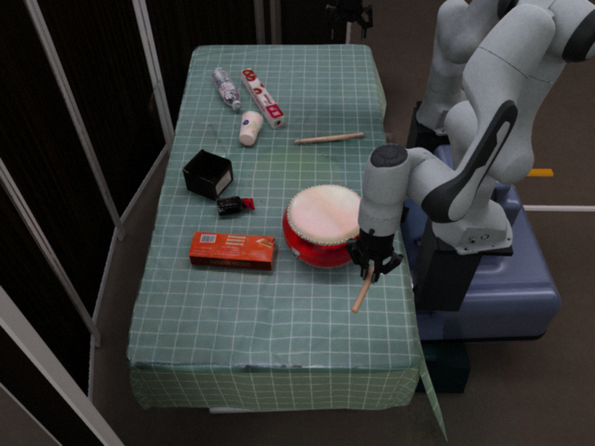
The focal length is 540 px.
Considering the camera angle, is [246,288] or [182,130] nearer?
[246,288]

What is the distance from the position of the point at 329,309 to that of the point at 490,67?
711 millimetres

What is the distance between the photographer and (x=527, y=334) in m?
1.96

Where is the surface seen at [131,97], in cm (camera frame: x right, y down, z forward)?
(-71.7, -54.2, 232.4)

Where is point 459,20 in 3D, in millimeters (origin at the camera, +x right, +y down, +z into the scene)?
(463, -581, 1544)

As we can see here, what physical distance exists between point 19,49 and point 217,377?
3.642 feet

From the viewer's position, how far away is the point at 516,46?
37.89 inches

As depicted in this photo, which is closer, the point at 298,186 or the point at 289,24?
the point at 298,186

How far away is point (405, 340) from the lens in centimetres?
134.3

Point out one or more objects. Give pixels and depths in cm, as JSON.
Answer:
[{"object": "clear plastic water bottle", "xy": [222, 80], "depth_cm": 194.5}, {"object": "paper cup", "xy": [247, 135], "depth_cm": 177.3}, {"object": "black bottle", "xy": [226, 209], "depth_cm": 158.0}, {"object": "orange box", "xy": [204, 243], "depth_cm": 149.0}, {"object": "black open box", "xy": [209, 169], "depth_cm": 172.6}, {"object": "wooden drumstick", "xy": [361, 298], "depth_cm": 120.5}]

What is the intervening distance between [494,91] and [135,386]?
108.0 cm

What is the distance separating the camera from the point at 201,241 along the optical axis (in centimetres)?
149.4

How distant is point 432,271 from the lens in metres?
1.61

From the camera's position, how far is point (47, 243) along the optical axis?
5.657 ft

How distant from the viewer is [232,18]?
249.2 centimetres

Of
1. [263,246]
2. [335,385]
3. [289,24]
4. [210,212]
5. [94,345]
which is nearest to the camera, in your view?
[335,385]

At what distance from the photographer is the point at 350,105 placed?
194.0cm

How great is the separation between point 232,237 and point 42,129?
74.5 cm
